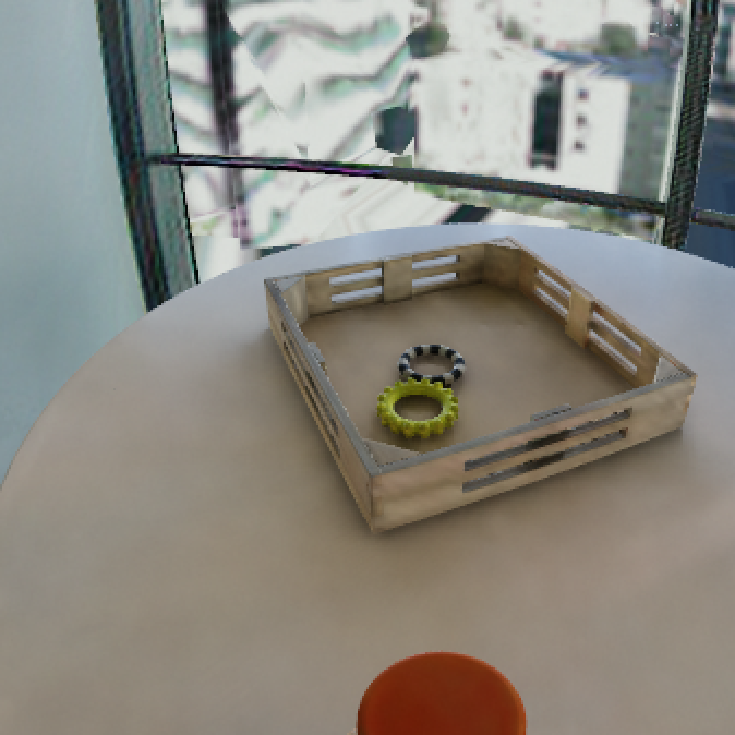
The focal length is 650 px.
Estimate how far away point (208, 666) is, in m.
0.34
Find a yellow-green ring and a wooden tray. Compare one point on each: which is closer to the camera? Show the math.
Yellow-green ring: at (389, 419), depth ≈ 51.2 cm
Wooden tray: at (515, 360), depth ≈ 59.9 cm
Compare the depths: 51.2 < 59.9
Closer to the camera: yellow-green ring
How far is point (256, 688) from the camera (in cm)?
32.8
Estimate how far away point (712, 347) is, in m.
0.63
